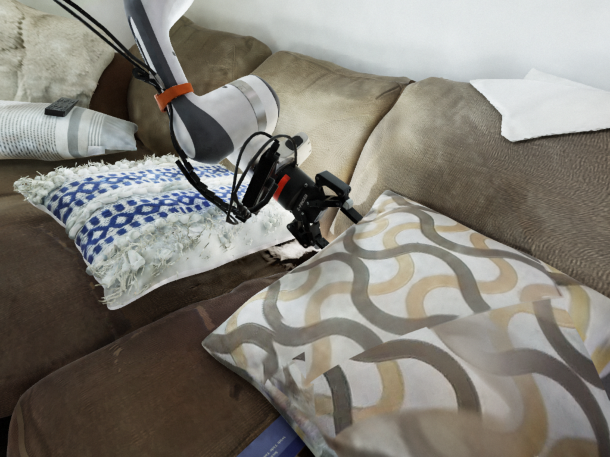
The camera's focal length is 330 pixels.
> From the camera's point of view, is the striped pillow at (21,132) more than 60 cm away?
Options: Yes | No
Yes
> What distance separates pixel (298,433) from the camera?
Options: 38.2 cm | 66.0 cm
38.2 cm
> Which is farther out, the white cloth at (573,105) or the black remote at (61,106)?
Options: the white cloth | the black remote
the black remote
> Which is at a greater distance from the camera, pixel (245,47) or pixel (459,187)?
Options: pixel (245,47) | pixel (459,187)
pixel (245,47)
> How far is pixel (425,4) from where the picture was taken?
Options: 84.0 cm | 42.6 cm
84.0 cm
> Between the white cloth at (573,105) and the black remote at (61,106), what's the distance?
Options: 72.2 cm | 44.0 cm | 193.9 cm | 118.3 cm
118.3 cm
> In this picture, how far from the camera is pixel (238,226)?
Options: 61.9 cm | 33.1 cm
61.9 cm
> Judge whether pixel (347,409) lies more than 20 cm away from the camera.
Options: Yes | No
Yes
